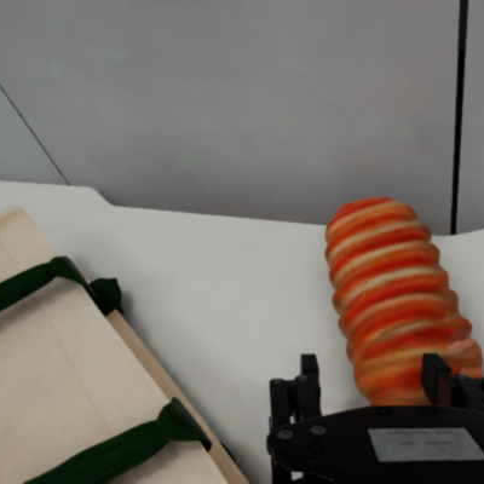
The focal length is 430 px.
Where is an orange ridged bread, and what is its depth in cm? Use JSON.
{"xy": [403, 310], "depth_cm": 22.2}
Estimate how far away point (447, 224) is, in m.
0.329
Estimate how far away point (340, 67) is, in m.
0.271
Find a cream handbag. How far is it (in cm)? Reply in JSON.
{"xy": [128, 451], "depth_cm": 15.8}
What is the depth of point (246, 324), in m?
0.280
